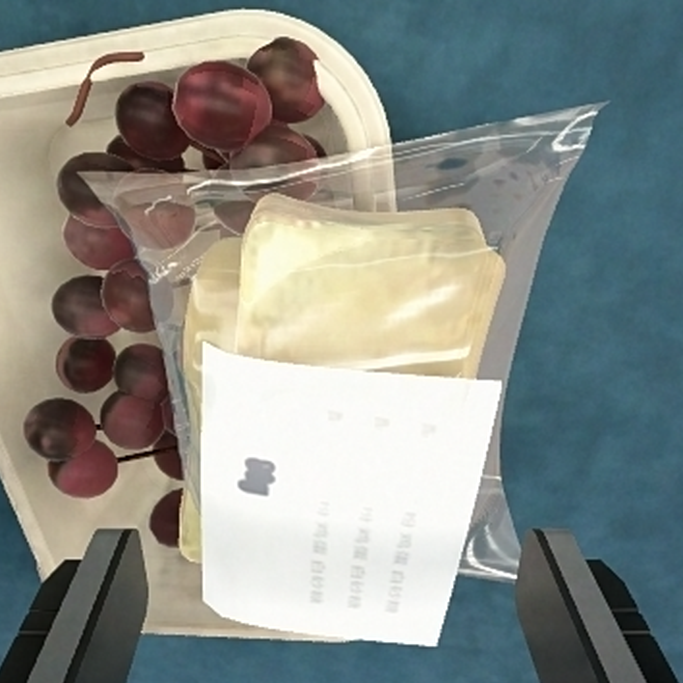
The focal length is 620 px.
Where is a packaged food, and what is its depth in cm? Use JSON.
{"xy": [363, 330], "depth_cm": 10.7}
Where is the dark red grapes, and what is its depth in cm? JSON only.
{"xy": [217, 107], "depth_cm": 11.7}
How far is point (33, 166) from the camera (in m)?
0.191
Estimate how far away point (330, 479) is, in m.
0.120
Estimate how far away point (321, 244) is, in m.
0.108
